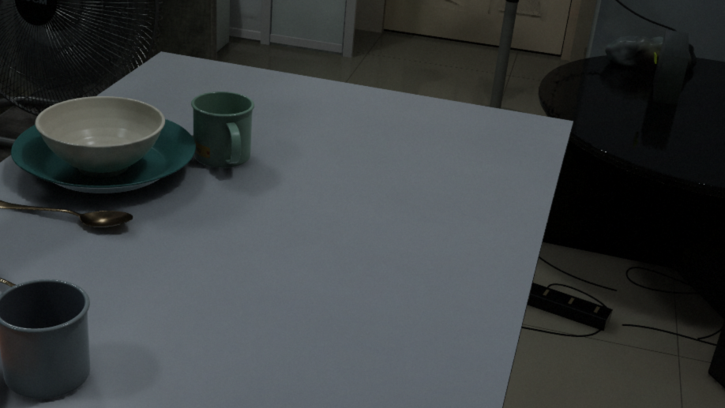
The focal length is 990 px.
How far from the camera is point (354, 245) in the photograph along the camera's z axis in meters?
1.226

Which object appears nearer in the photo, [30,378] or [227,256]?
[30,378]

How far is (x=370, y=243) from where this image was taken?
4.046ft

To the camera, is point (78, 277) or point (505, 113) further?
point (505, 113)

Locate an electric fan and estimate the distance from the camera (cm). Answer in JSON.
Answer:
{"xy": [92, 16], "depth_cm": 198.1}

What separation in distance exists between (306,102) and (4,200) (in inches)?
21.62

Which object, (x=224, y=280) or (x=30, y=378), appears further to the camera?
(x=224, y=280)

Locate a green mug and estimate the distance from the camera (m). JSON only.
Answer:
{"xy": [229, 111], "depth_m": 1.428}

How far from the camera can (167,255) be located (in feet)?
3.830

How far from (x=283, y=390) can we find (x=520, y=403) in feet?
4.290

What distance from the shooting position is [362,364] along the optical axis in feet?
3.320

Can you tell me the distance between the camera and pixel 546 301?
249.5cm

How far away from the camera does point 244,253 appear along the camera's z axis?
118.6 cm

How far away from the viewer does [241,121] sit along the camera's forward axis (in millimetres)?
1361

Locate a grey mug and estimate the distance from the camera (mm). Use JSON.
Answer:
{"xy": [52, 311], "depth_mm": 964}

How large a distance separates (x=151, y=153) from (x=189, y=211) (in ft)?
0.556

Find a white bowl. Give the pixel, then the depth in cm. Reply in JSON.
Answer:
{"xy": [97, 141], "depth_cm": 137.0}

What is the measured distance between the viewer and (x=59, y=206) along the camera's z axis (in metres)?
1.250

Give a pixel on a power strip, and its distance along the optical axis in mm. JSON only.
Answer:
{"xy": [555, 305], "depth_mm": 2486}

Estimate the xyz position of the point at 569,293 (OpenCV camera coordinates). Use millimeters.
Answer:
(538, 235, 2596)

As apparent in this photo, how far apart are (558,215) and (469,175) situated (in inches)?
55.47

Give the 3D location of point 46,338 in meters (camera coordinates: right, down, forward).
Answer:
(-0.288, 0.123, 0.885)
